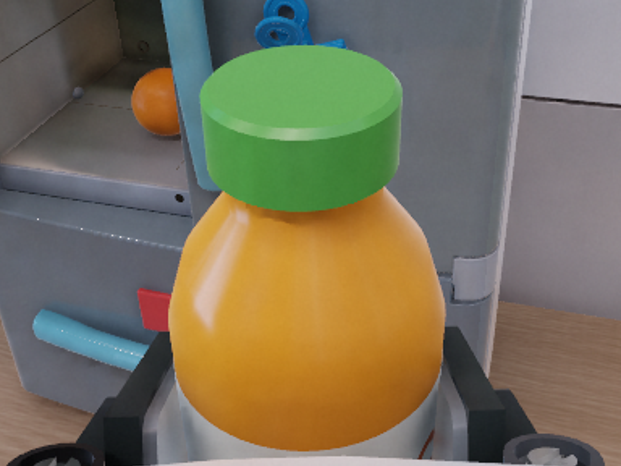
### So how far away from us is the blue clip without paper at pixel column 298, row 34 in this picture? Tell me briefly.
0.373 meters from the camera.

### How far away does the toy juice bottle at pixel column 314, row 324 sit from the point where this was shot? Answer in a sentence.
The toy juice bottle at pixel column 314, row 324 sits about 0.102 meters away.

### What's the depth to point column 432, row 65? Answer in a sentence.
I'd estimate 0.392 meters.

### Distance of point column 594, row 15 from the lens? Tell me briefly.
Looks like 0.595 meters.

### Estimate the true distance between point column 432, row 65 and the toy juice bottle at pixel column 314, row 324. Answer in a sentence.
I get 0.312 meters.

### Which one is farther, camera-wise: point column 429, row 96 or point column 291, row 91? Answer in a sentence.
Point column 429, row 96 sits farther back.

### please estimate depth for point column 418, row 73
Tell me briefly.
0.396 meters from the camera.

